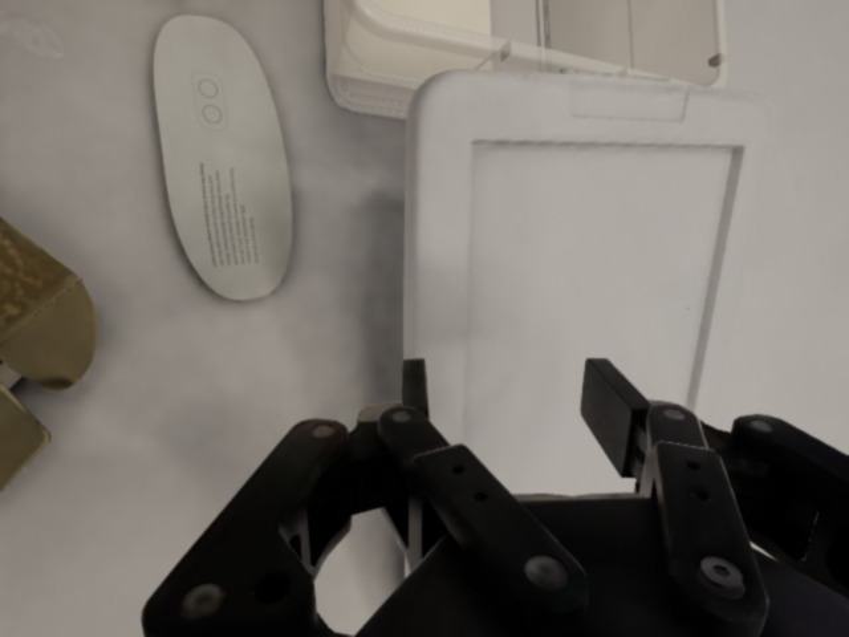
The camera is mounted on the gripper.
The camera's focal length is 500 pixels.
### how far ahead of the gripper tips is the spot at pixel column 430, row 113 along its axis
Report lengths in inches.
1.5 in.

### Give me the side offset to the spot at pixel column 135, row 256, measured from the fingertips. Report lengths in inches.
Left by 6.5 in.

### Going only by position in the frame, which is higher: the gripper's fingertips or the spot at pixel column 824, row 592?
The gripper's fingertips.

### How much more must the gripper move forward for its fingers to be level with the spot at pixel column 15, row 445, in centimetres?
0.7 cm.

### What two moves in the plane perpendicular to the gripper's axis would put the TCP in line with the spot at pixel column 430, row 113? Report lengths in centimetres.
Left by 2.3 cm; up by 8.7 cm.

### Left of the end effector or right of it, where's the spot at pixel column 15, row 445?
Left.

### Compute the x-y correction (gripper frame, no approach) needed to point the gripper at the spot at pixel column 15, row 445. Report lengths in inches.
Left by 6.9 in; down by 1.1 in.

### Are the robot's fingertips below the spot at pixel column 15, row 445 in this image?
No.

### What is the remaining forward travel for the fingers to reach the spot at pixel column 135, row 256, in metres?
0.092 m.

